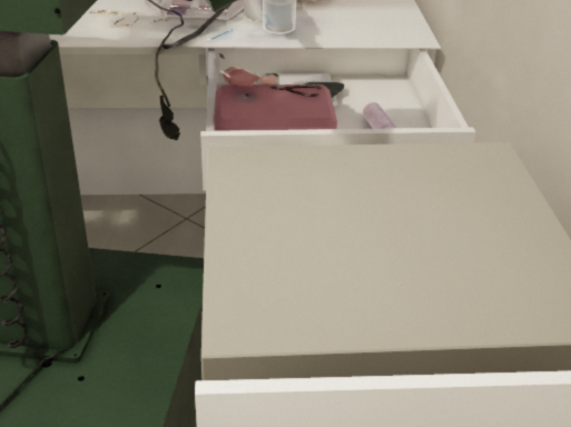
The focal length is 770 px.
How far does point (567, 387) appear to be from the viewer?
78.1cm

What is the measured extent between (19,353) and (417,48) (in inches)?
38.41

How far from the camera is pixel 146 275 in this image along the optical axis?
1581 millimetres

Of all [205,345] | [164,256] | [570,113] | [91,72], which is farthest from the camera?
[91,72]

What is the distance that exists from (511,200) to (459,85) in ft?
1.887

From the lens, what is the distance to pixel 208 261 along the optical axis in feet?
2.978

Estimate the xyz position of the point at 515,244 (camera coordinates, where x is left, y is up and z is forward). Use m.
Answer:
(-0.283, -0.037, 0.948)

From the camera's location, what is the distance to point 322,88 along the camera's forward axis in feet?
4.999

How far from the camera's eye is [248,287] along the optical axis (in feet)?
2.861

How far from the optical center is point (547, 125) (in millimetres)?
1162

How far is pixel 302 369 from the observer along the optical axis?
0.804m

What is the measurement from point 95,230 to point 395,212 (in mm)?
1433

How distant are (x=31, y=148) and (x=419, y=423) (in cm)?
69.7

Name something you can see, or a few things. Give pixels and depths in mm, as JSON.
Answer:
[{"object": "pale pink cylinder", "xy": [378, 122], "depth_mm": 1470}]

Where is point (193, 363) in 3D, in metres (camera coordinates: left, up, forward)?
(0.176, -0.285, 1.486)

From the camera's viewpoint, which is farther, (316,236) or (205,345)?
(316,236)

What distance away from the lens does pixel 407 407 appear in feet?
2.576
